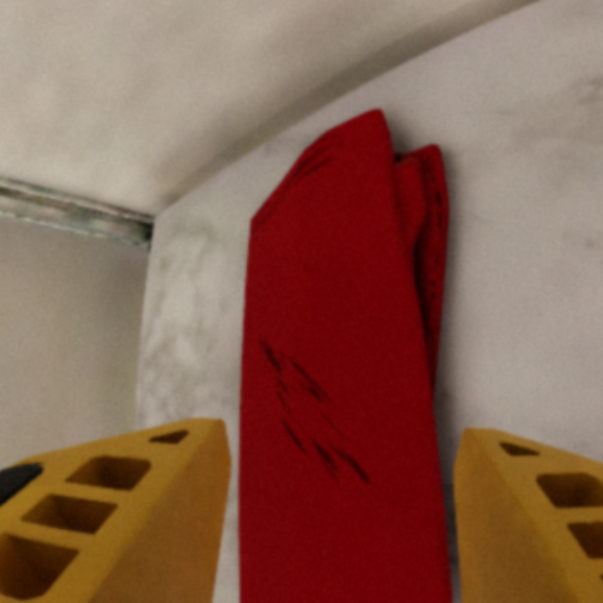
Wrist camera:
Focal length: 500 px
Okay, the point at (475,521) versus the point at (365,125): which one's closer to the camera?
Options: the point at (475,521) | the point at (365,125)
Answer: the point at (475,521)
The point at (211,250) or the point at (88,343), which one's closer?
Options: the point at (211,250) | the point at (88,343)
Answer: the point at (211,250)
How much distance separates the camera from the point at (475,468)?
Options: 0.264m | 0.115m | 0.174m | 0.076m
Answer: 0.076m
